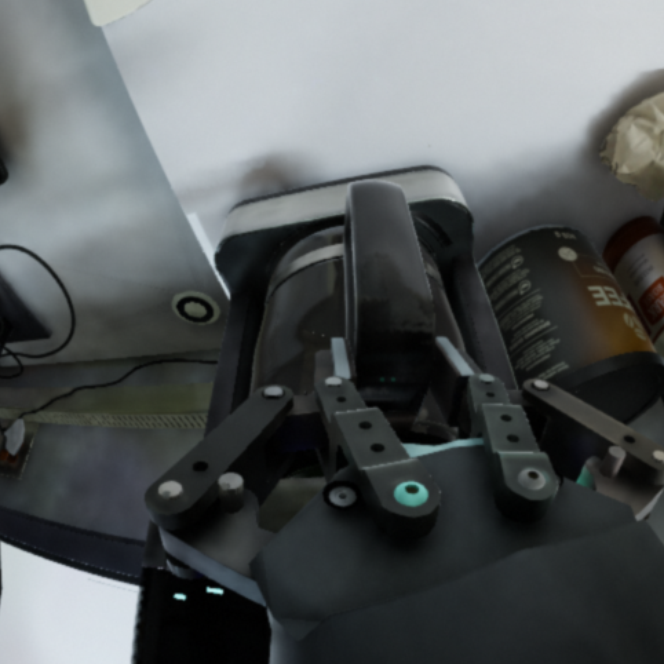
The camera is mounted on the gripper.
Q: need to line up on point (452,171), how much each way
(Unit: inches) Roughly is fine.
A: 3 in to the right and 3 in up should do it.
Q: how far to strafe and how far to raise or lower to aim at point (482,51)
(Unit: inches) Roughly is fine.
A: Move the gripper 3 in to the right and 7 in up.
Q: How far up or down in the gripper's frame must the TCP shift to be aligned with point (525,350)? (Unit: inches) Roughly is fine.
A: The TCP, moving up or down in the gripper's own frame to center on point (525,350), needs to go 2 in down.
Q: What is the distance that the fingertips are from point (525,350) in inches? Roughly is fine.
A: Something like 7 in.
